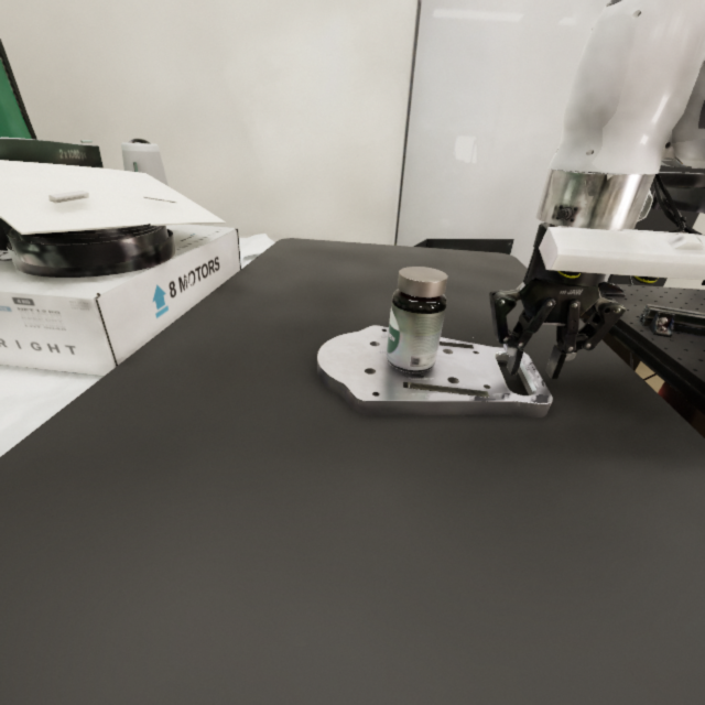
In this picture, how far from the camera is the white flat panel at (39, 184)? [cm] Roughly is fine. 49 cm
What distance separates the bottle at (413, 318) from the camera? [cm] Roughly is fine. 40 cm
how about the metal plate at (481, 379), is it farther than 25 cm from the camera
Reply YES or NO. YES
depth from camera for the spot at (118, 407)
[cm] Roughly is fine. 39 cm
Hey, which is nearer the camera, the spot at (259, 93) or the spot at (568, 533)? The spot at (568, 533)
